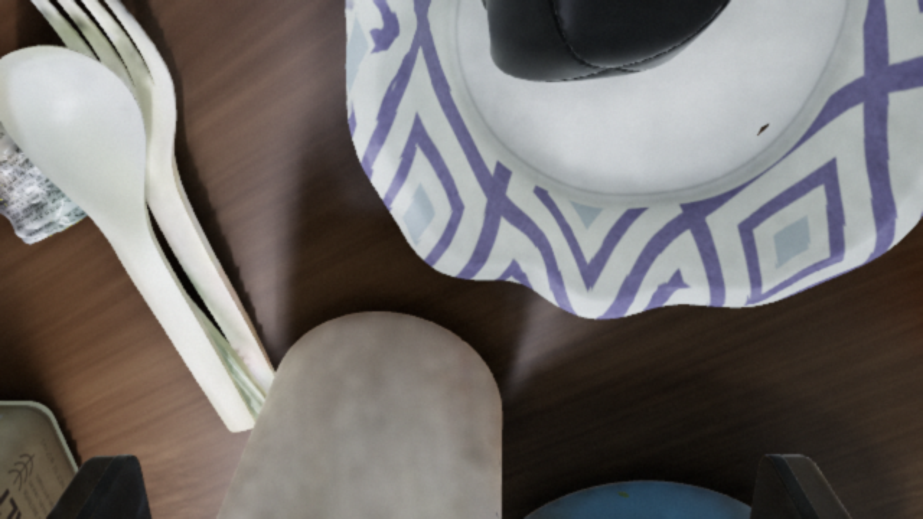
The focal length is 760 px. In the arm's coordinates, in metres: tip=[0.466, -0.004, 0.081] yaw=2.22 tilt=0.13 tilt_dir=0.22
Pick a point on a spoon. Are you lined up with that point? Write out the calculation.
Spoon: pixel (38, 87)
Where the gripper would land: (477, 164)
Offset right in the image ≈ -0.120 m
Offset up in the image ≈ 0.019 m
Image right, in the arm's axes = (cos(yaw), sin(yaw)) = (cos(2.22), sin(2.22)) = (-0.605, 0.797)
Image up, in the arm's axes = (-sin(yaw), cos(yaw)) = (-0.797, -0.605)
Move = offset right · image right + offset up · image up = -0.120 · (-0.605, 0.797) + 0.019 · (-0.797, -0.605) = (0.057, -0.107) m
Goal = tip + move = (0.466, -0.004) + (0.057, -0.107) = (0.523, -0.111) m
Length of the move = √(0.057² + (-0.107)²) = 0.121 m
Lined up (within 0.02 m)? 0.121 ≥ 0.02, so no
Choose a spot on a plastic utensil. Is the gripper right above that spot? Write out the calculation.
Plastic utensil: pixel (198, 250)
Where the gripper would land: (477, 164)
Offset right in the image ≈ -0.085 m
Offset up in the image ≈ -0.031 m
Image right, in the arm's axes = (cos(yaw), sin(yaw)) = (cos(2.22), sin(2.22)) = (-0.605, 0.797)
Image up, in the arm's axes = (-sin(yaw), cos(yaw)) = (-0.797, -0.605)
Move = offset right · image right + offset up · image up = -0.085 · (-0.605, 0.797) + (-0.031) · (-0.797, -0.605) = (0.076, -0.049) m
Goal = tip + move = (0.466, -0.004) + (0.076, -0.049) = (0.542, -0.053) m
Length of the move = √(0.076² + (-0.049)²) = 0.090 m
Lined up (within 0.02 m)? 0.090 ≥ 0.02, so no
